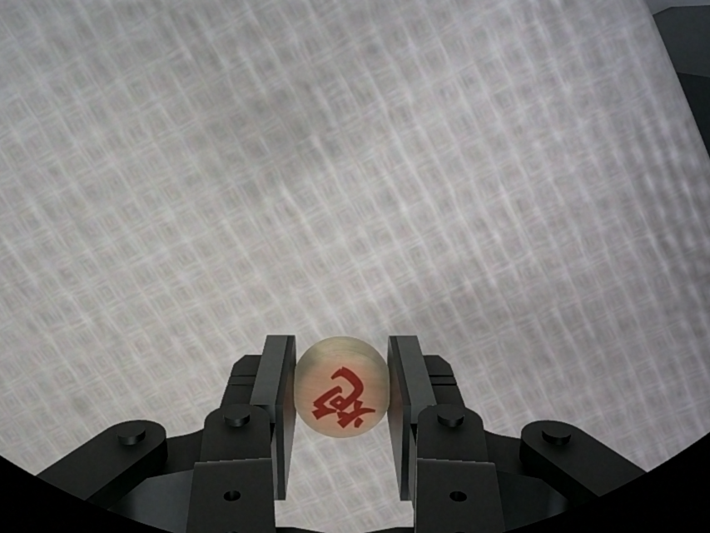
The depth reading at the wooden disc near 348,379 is 171 millimeters.
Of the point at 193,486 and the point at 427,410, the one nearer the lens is the point at 193,486.
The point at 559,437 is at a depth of 127 millimeters.
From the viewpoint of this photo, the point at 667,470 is 16 millimeters away.
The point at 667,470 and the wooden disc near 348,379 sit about 157 millimeters from each other.
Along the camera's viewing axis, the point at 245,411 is 134 millimeters out.
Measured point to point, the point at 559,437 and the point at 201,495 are 62 millimeters apart.
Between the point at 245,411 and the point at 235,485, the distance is 28 millimeters.
